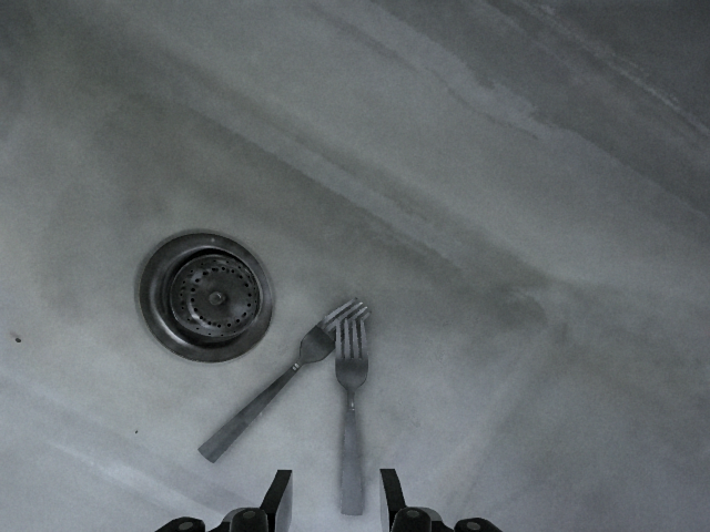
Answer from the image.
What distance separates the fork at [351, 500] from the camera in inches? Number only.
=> 12.7
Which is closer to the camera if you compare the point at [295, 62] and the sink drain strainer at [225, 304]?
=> point at [295, 62]
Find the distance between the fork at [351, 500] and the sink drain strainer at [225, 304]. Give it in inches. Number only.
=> 8.3
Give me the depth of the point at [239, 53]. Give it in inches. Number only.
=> 7.5
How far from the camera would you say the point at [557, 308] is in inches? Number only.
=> 10.8
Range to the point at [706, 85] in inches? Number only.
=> 3.8
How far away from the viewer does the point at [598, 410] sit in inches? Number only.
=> 8.7
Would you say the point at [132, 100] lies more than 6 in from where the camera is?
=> Yes.
